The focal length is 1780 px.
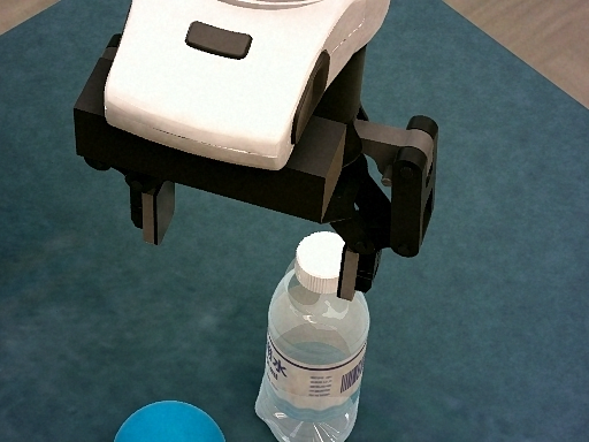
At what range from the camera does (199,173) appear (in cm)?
61.4

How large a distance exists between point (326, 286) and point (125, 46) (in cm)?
34.4

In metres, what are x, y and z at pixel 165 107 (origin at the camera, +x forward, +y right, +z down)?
(0.581, -0.042, -0.037)

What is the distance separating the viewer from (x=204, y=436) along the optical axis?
0.966m

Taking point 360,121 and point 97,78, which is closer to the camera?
point 97,78

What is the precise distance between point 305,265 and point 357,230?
19.3 cm

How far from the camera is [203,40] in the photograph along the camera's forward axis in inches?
23.09

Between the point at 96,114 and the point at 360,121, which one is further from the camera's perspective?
the point at 360,121

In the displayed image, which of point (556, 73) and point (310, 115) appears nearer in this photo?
point (310, 115)

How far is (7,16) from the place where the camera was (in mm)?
2248

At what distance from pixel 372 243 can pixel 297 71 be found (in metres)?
0.154

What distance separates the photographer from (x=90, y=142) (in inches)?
24.38

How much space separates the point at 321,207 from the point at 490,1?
173.7 centimetres

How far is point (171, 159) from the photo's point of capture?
24.11 inches

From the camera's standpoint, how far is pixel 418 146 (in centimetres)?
68.2

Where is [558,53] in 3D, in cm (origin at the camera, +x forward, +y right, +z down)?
(225.4, 33.4, -21.1)

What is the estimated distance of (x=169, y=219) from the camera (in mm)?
782

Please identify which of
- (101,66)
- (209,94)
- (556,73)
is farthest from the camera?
(556,73)

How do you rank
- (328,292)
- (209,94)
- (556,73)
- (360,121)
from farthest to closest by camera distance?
1. (556,73)
2. (328,292)
3. (360,121)
4. (209,94)

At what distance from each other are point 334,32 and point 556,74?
167.2cm

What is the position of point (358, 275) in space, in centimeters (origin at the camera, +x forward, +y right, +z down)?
(75.2, 2.7, 2.3)

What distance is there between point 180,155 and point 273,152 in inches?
1.73

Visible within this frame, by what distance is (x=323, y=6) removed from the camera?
0.592m
